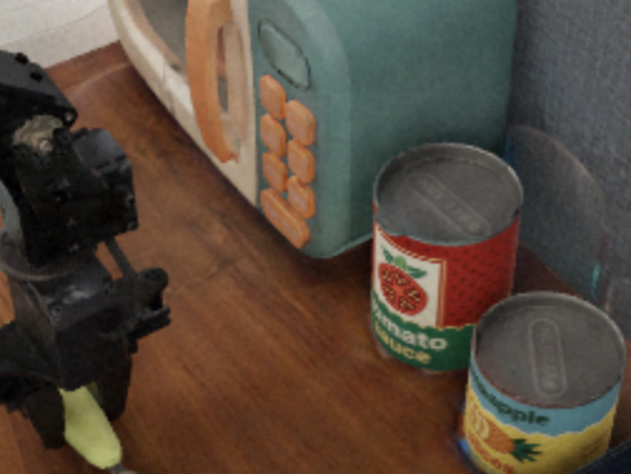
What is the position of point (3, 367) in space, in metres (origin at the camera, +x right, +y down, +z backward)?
(-0.124, 0.052, -0.598)

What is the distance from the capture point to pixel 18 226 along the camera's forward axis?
56.1 centimetres

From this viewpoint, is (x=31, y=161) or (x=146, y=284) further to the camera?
(x=146, y=284)

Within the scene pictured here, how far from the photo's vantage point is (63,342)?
0.571 meters

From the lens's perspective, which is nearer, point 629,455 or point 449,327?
point 629,455

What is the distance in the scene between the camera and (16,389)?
2.017 ft

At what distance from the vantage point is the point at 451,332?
0.670 m

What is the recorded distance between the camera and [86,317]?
570mm

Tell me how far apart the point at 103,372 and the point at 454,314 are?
6.34 inches

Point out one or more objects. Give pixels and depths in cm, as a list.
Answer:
- tomato sauce can [414, 284]: 65.4 cm

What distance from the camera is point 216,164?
0.785 metres

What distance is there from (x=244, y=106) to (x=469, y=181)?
0.123 metres

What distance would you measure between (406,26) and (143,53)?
0.712 ft

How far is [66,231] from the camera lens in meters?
0.558

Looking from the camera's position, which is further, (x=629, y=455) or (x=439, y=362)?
(x=439, y=362)

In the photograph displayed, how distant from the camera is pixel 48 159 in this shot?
53.1 centimetres

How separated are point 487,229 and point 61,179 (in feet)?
0.626

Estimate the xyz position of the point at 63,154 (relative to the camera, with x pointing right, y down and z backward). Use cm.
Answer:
(-8.8, -2.9, -53.3)
